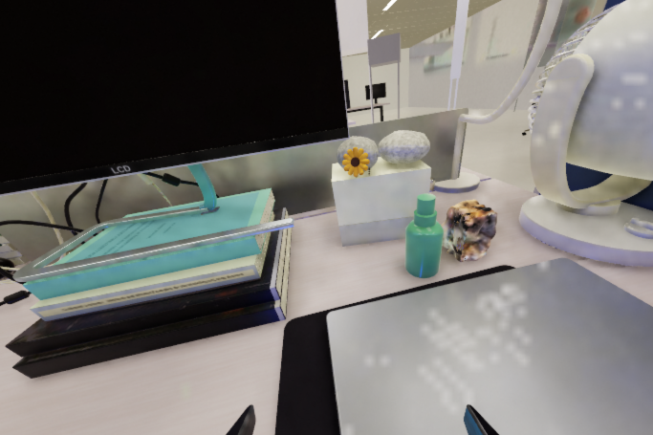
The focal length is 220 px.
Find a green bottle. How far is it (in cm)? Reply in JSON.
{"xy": [423, 251], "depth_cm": 28.1}
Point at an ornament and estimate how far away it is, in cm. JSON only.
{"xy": [364, 155], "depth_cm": 28.7}
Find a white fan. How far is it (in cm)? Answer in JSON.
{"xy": [643, 76], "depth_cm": 20.1}
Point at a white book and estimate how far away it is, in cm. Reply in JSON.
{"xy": [71, 305], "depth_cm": 25.5}
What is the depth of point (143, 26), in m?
0.20
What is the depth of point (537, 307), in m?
0.22
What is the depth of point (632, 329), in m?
0.20
